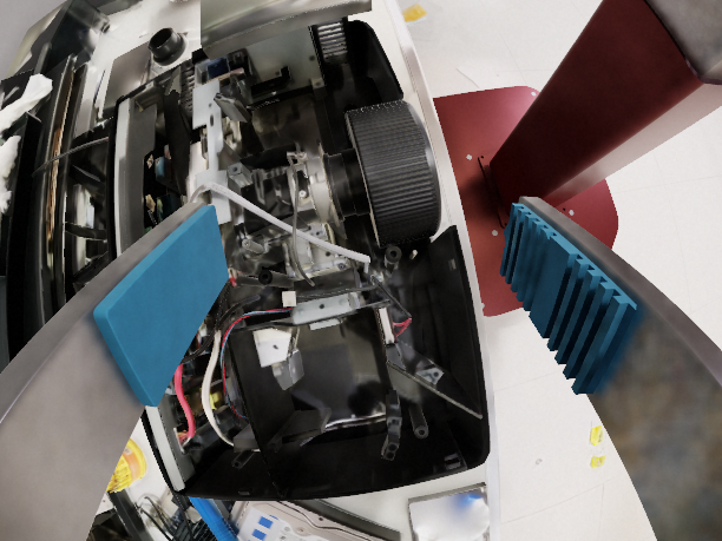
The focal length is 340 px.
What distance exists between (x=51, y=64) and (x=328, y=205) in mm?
454

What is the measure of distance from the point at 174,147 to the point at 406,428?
283 millimetres

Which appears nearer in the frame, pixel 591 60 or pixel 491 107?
pixel 591 60

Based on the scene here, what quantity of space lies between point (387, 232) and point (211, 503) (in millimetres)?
278

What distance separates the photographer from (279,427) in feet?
0.698

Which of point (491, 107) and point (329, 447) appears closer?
point (329, 447)

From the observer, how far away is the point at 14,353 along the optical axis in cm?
18.2

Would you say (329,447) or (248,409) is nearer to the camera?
(248,409)

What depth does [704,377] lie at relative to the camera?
24mm

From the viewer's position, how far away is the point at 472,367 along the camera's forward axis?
18.7cm

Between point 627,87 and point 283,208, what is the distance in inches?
13.88

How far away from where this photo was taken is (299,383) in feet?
0.844

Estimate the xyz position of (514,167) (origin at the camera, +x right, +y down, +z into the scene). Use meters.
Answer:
(0.285, -0.189, 0.562)

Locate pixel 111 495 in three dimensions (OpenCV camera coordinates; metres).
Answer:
(-0.278, 0.253, 0.245)

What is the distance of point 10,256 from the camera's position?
7.28 inches

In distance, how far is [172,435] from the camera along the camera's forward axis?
7.24 inches

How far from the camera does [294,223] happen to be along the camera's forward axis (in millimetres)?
182
